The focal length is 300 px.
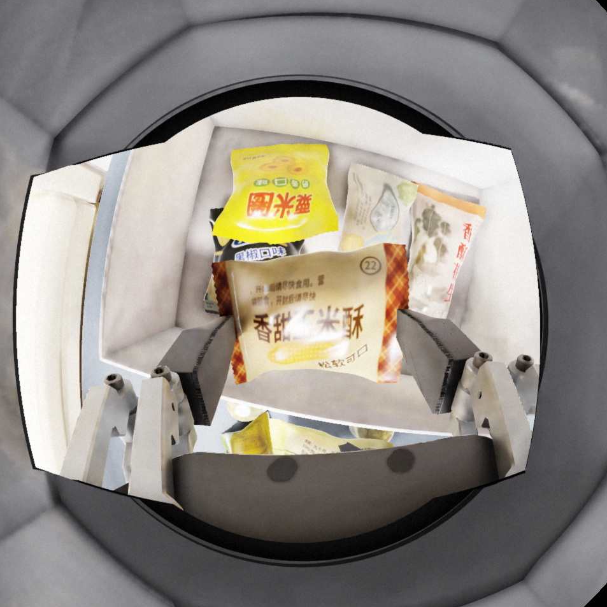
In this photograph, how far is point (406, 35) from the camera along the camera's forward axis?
0.53 inches

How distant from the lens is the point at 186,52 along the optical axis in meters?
0.01

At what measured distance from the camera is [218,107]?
1.4 centimetres

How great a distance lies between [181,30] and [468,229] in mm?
282

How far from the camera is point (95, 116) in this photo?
0.01 meters

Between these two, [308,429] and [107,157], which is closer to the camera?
[308,429]

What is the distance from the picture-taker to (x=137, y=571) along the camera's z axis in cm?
1.1

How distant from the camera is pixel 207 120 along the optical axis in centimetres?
23.0

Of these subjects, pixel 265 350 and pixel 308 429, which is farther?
pixel 308 429

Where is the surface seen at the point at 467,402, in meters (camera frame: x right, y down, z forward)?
(0.044, 0.026, 0.068)

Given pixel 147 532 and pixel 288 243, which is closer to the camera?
pixel 147 532

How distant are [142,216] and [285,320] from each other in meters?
0.13

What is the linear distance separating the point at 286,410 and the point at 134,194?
160 mm

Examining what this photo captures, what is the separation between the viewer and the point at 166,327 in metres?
0.25

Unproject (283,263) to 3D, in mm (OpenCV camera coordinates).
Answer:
(-8, -16, 115)

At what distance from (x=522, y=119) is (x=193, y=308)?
283 millimetres

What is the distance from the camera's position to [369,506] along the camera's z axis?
3.6cm
